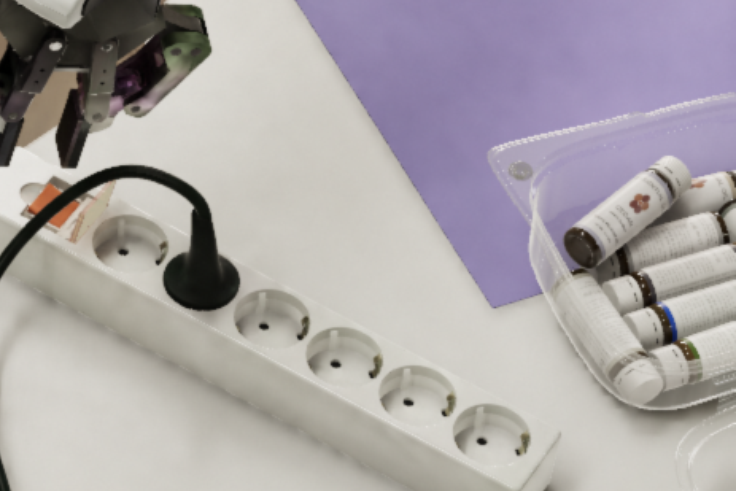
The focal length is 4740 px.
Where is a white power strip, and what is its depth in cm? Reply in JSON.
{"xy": [436, 407], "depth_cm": 237.1}
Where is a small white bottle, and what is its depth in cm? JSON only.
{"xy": [639, 205], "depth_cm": 243.5}
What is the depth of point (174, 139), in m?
2.52
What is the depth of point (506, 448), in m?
2.36
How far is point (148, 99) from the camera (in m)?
2.30
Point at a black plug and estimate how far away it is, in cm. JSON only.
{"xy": [204, 272], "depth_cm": 237.5}
